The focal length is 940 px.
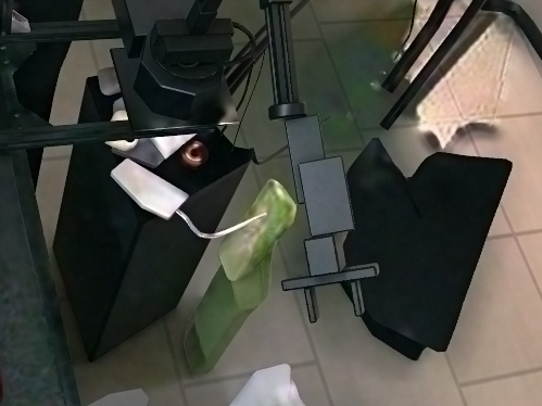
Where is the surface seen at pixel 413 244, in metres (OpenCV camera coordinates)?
(0.308, 0.092, 2.051)

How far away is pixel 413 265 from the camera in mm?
2021

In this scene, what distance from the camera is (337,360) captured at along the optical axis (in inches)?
80.48

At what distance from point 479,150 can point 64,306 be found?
3.865 ft

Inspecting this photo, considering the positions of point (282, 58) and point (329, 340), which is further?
point (329, 340)

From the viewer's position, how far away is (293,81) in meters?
0.963

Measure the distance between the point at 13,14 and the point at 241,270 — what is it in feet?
1.893

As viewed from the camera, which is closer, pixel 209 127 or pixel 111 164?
pixel 209 127

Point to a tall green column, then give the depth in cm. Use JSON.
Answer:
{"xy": [236, 301], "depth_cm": 160.7}

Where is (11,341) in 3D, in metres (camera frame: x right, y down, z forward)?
(-0.301, 0.160, 1.063)

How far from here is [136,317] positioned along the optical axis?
1.819 metres

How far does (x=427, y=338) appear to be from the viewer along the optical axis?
6.395 ft

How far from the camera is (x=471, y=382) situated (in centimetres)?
211.8

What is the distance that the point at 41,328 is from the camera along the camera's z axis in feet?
3.549

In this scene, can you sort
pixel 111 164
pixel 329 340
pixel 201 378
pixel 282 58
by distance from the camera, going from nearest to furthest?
pixel 282 58, pixel 111 164, pixel 201 378, pixel 329 340

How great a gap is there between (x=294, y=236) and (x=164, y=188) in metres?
0.808

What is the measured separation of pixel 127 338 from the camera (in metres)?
1.907

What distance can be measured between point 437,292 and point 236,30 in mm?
893
